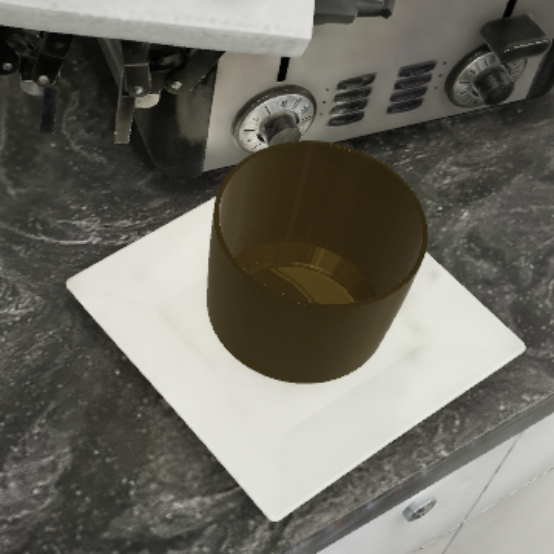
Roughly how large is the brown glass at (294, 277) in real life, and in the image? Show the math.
Actual size ≈ 12.8 cm
Edge pixels: (249, 368), (359, 149)
Size in the image = √((359 − 249)² + (368 − 149)²) = 245 px
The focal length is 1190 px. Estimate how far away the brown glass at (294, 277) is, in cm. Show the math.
Depth = focal length × actual size / size in the image = 1190 × 12.8 / 245 = 62.2 cm
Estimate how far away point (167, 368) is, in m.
0.642
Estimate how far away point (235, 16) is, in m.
0.433
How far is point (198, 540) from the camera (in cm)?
60.2
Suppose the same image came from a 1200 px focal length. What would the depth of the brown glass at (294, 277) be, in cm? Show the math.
Depth = focal length × actual size / size in the image = 1200 × 12.8 / 245 = 62.7 cm
